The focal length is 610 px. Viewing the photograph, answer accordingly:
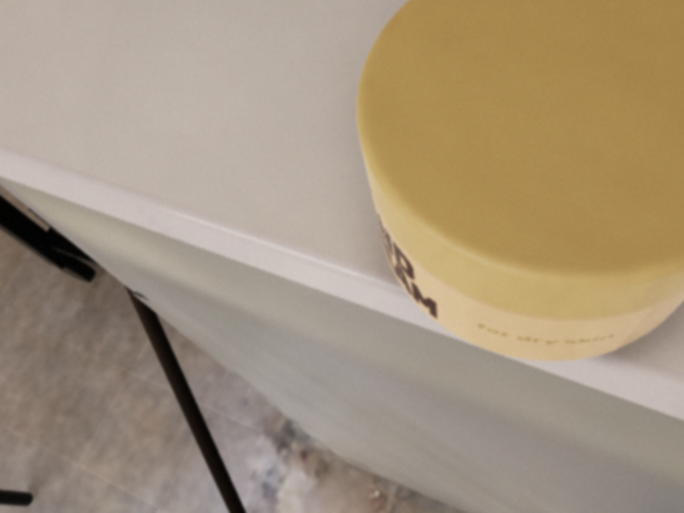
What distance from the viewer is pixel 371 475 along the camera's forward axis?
0.954 meters

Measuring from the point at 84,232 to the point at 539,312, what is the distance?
202mm

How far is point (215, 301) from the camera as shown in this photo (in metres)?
0.259

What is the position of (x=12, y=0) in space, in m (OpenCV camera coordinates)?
(-0.107, -0.083, 0.198)

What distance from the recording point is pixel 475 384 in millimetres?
203

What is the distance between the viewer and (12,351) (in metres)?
1.147

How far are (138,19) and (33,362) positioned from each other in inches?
43.45

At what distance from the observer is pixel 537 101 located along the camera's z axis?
97mm

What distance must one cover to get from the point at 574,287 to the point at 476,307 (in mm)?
21

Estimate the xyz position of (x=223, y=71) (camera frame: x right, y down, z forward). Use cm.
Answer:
(-3.3, -5.2, 17.0)

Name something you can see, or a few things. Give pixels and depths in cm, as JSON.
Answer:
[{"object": "yellow jar", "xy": [432, 289], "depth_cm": 11.1}]

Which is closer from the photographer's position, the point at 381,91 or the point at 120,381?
the point at 381,91

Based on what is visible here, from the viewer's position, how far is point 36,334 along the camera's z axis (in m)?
1.154

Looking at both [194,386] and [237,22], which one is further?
[194,386]

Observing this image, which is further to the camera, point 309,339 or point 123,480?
point 123,480

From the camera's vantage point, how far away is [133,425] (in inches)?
41.30

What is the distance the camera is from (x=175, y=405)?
41.42 inches

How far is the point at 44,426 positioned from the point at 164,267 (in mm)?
989
